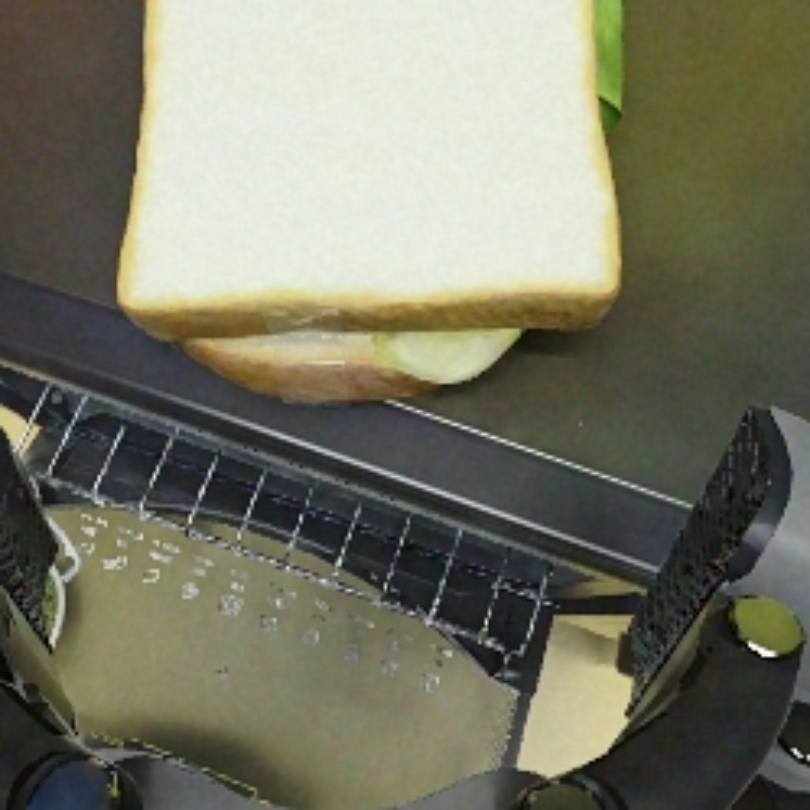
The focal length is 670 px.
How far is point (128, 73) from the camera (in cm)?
19.5
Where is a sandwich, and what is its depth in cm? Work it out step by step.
Location: (421, 161)
Edge pixels: (139, 139), (605, 139)
Size in pixels = 605 - 139 = 466 px
Real size ≈ 10.6 cm
Depth = focal length · real size / size in pixels = 670 · 10.6 / 466 = 15.2 cm
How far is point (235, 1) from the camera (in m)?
0.160
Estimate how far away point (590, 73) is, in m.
0.151
